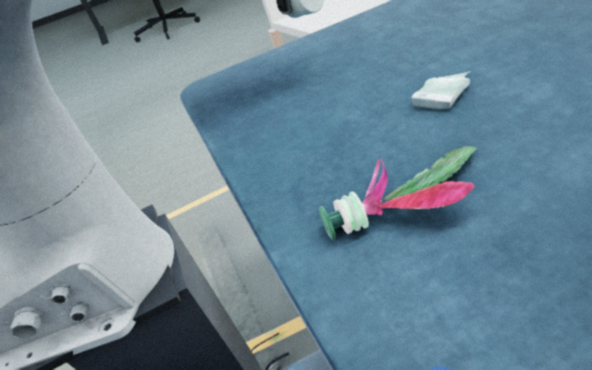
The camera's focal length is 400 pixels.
The spot at pixel (46, 104) — depth?
about 32.3 cm

Calculate the distance from the feathered shuttlecock at pixel (422, 190) to the spot at pixel (558, 283).
about 14.2 cm

Please tell me the depth of the feathered shuttlecock at pixel (422, 190) as seen from the camera.
about 41.7 cm

I want the one farther from the camera, the spot at pixel (372, 17) or the spot at pixel (558, 283).
the spot at pixel (372, 17)

Quick one: depth of the spot at pixel (424, 292)?
about 35.9 cm

Which of the spot at pixel (370, 162) or the spot at pixel (359, 117) is the shorter distance from the camera?
the spot at pixel (370, 162)

Quick one: depth of the spot at pixel (543, 37)?
about 64.4 cm

